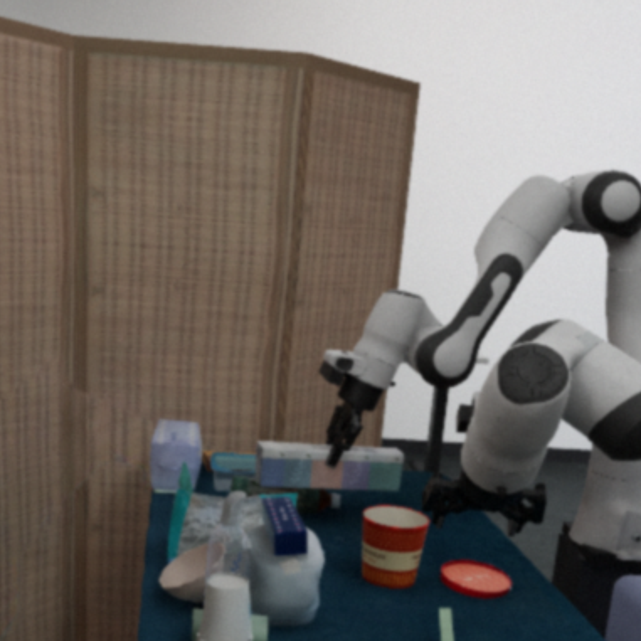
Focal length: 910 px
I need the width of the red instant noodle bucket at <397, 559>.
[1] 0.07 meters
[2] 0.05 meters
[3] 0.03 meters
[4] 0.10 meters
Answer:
4
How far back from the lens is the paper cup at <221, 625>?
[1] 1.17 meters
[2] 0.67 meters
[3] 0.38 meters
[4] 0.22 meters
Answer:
1
